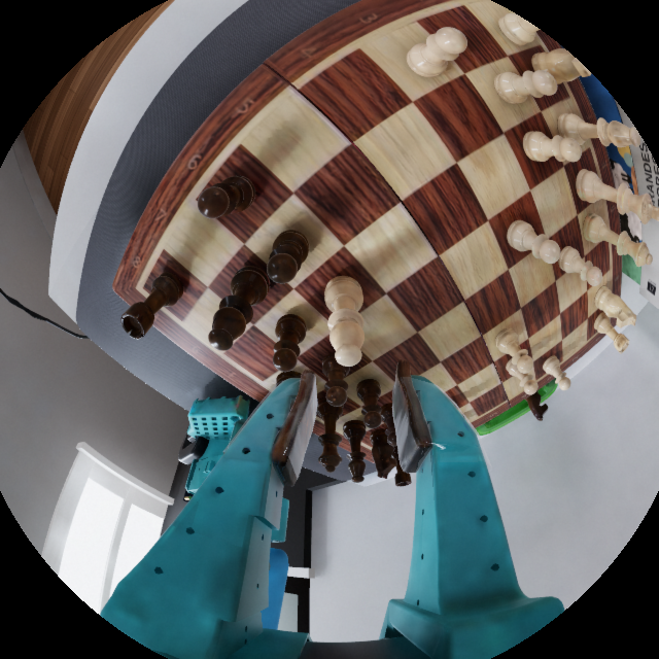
<question>Any idea how far the white pawn at (550, 363) is from the dark brown rook at (162, 289), in m? Round it.</question>
<answer>Approximately 0.25m.</answer>
<question>How far away from the viewer does point (539, 276) sit, in m? Round it.</question>
<answer>Roughly 0.11m from the viewpoint.</answer>
<question>Please identify which of the white pawn at (550, 363) and the black pawn at (279, 272) is nearest the camera.</question>
<answer>Pretty sure it's the black pawn.</answer>
<question>Seen from the camera, which is farther off, point (232, 354) or point (527, 191)?</question>
<answer>Point (232, 354), I'd say.</answer>
